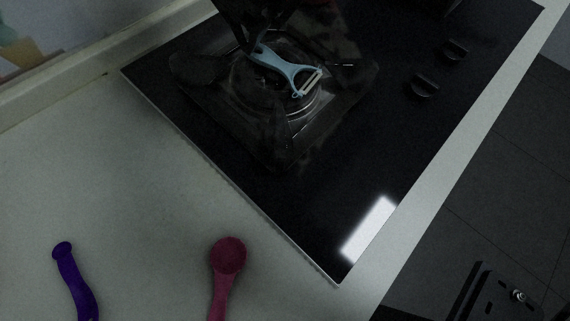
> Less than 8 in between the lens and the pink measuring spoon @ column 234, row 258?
No.
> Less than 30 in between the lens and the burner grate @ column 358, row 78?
Yes.
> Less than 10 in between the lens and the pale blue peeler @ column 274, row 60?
No.
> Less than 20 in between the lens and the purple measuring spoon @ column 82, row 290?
Yes.
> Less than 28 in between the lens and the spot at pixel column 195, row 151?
Yes.
